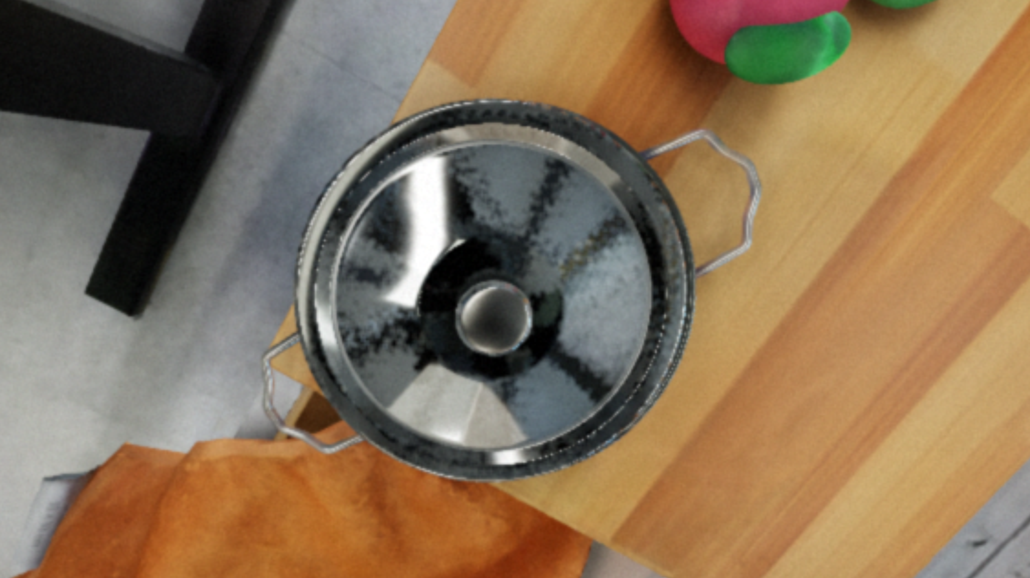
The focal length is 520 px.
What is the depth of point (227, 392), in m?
0.78
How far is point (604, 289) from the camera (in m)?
0.13
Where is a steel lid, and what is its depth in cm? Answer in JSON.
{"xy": [520, 264], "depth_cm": 12.7}
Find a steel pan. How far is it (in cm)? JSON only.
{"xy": [677, 357], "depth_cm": 13.7}
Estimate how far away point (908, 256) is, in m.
0.16
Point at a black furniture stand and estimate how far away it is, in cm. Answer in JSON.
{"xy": [136, 79], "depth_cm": 49.5}
